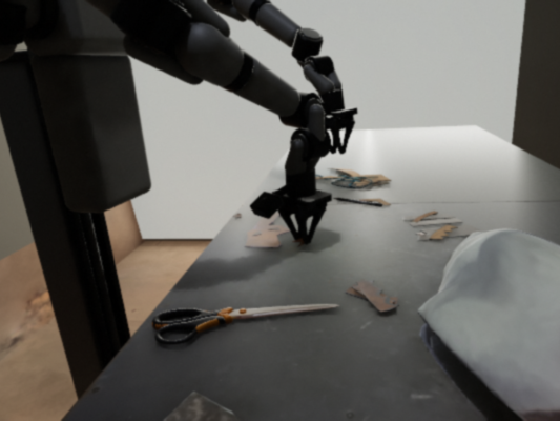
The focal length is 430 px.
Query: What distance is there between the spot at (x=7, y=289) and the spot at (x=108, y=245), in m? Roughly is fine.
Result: 1.4 m.
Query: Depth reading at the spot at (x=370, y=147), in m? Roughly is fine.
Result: 1.8 m.
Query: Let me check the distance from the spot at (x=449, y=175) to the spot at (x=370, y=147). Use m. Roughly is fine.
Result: 0.5 m.
